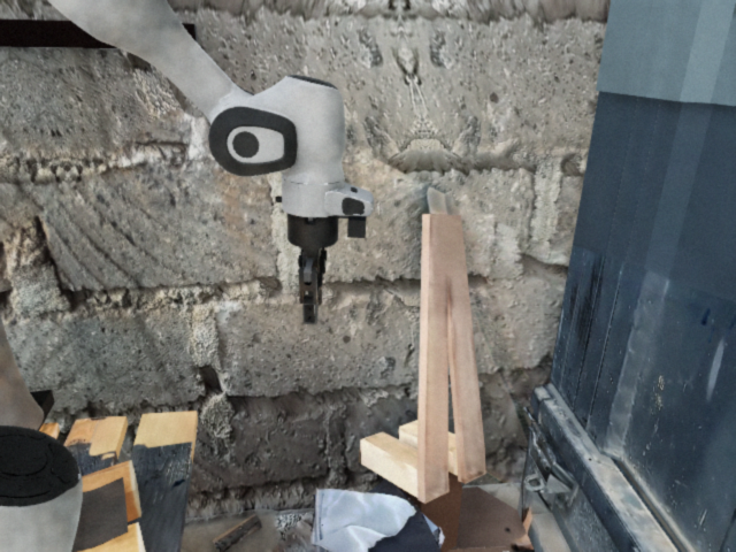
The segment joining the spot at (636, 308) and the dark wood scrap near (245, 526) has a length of 891 mm.
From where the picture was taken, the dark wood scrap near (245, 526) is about 1073 mm away.
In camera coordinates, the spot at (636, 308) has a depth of 692 mm.
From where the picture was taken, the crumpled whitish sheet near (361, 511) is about 869 mm away.
